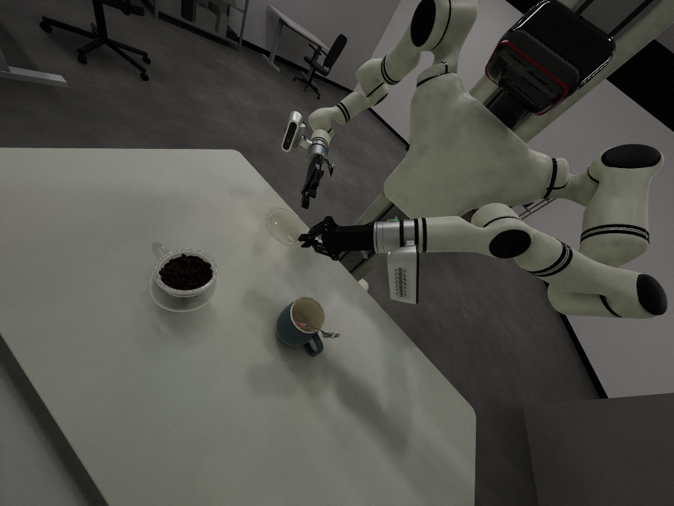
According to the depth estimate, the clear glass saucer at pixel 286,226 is 428 millimeters from the camera.
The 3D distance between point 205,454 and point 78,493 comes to 138 millimeters.
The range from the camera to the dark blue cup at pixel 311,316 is 495 millimeters.
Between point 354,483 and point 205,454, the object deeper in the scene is point 354,483.
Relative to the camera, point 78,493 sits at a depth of 259 millimeters.
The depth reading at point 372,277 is 1941 millimeters.
